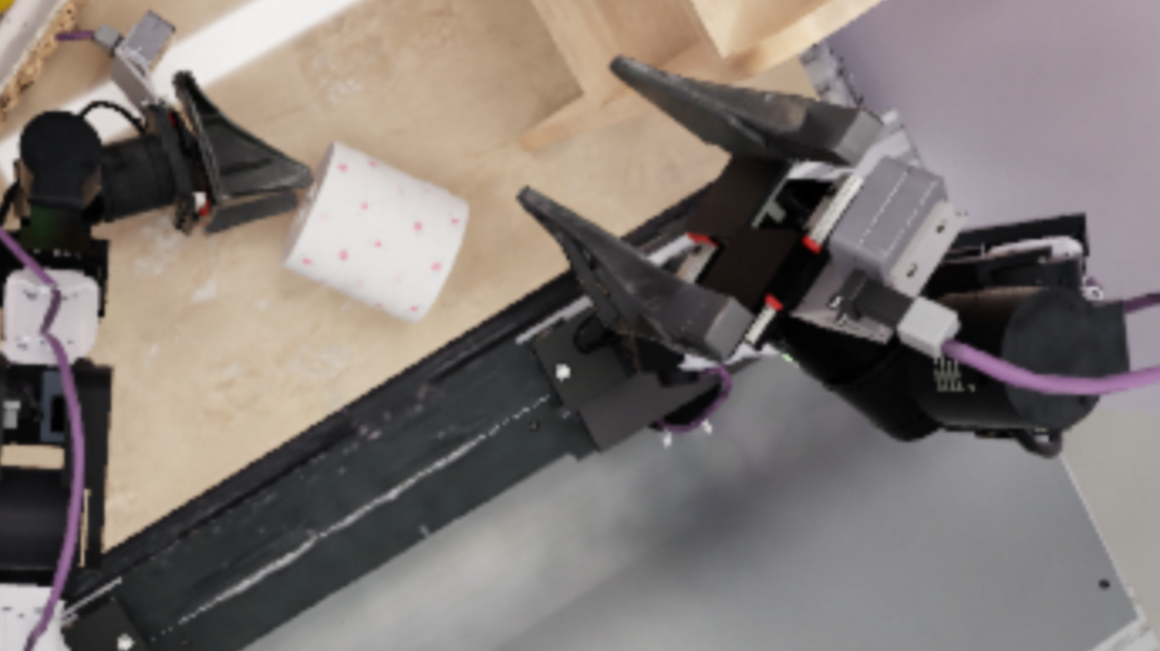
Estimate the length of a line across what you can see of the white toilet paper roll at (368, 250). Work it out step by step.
Actual span ≈ 10.6 cm
Opposite edges: (348, 296), (403, 172)
Span in the image = √((403 − 348)² + (296 − 172)²) = 136 px
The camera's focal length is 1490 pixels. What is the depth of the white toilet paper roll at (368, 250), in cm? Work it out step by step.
Depth = focal length × actual span / span in the image = 1490 × 10.6 / 136 = 116.1 cm
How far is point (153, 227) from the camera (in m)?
1.222
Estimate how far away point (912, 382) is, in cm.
63.1
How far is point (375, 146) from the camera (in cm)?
125.1
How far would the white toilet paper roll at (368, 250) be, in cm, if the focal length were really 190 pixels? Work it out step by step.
Depth = focal length × actual span / span in the image = 190 × 10.6 / 136 = 14.8 cm
